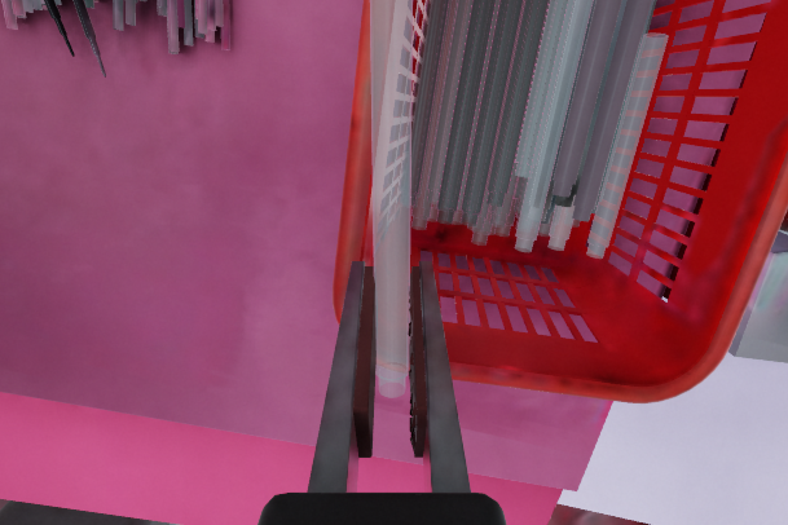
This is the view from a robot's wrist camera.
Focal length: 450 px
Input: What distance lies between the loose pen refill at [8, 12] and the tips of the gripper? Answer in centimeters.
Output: about 22.5 centimeters
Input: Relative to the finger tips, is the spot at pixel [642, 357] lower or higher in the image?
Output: lower
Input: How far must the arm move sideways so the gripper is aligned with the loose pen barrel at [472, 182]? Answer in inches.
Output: 1.4 inches right
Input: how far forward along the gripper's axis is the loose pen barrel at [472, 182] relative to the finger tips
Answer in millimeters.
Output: about 83 millimeters
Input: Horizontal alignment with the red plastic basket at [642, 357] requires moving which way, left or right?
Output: right
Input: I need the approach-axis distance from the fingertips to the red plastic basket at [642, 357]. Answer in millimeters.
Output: about 15 millimeters
